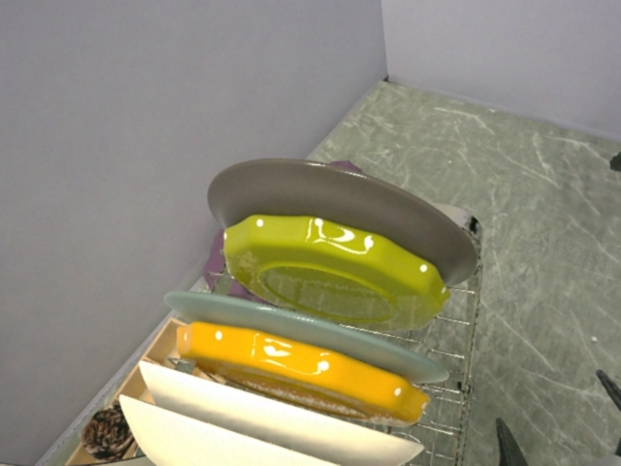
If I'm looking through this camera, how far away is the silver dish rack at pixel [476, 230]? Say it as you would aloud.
Forty-four centimetres.

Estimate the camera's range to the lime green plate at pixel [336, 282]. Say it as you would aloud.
Thirty-nine centimetres.

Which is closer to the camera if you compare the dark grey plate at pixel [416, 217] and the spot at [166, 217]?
The dark grey plate at pixel [416, 217].

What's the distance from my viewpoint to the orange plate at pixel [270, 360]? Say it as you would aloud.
Thirty centimetres.

